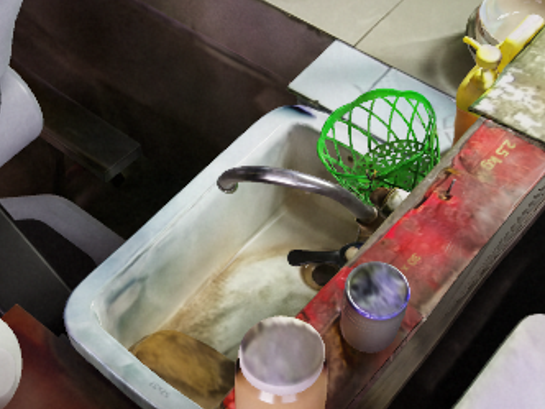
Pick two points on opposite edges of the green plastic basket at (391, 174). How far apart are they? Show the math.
Actual span ≈ 14.7 cm
Edge pixels: (332, 174), (435, 115)
Span in pixels = sqrt((435 - 332)^2 + (174 - 115)^2) = 119 px
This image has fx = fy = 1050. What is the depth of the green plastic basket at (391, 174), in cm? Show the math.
Depth = focal length * actual span / span in pixels = 1050 * 14.7 / 119 = 129.7 cm
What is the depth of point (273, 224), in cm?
162.4
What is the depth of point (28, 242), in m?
1.770
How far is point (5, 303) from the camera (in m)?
1.731
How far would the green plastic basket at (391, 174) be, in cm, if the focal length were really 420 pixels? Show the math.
Depth = focal length * actual span / span in pixels = 420 * 14.7 / 119 = 51.9 cm
